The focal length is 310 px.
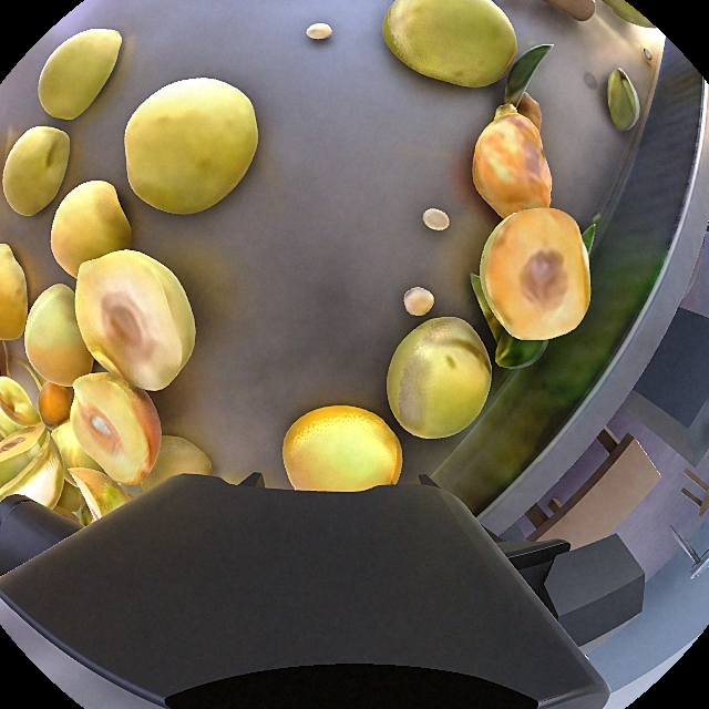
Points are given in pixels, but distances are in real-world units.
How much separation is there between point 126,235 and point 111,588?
15.9 cm

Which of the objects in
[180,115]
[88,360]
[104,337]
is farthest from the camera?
[88,360]

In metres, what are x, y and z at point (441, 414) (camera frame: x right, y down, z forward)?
(0.037, 0.026, 0.125)

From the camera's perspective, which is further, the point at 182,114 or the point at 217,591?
the point at 182,114

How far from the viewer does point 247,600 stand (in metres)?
0.014

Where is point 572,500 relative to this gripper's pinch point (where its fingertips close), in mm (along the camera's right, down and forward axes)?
(456, 239, 334)

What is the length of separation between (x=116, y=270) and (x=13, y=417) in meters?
0.171

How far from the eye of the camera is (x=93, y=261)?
0.282ft

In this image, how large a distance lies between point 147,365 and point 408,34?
0.584 ft

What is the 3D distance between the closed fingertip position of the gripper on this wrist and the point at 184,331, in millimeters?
97

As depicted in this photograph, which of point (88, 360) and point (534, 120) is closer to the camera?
point (534, 120)

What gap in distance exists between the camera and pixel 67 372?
12.3cm

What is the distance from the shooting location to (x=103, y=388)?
11.1cm

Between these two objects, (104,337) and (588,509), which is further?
(588,509)

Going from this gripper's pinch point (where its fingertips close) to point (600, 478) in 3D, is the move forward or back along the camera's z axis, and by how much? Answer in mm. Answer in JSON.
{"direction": "forward", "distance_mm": 301}

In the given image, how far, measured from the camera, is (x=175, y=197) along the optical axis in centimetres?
10.0

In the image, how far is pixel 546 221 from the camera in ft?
0.309

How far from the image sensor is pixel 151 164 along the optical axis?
0.084 m

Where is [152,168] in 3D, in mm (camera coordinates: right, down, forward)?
(-79, -72, 86)

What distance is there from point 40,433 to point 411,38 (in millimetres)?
302

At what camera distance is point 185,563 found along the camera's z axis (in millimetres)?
17

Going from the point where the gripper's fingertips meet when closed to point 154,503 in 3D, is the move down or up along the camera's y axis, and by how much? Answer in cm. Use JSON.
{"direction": "up", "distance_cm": 4.6}

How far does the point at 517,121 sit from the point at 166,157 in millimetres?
140

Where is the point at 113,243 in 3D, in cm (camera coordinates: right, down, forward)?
(-11.5, -5.3, 10.8)

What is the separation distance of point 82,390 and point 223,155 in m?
0.129

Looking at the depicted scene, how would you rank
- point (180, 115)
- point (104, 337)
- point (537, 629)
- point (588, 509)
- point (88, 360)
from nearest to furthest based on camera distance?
point (537, 629) < point (180, 115) < point (104, 337) < point (88, 360) < point (588, 509)

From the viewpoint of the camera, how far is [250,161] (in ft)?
0.358
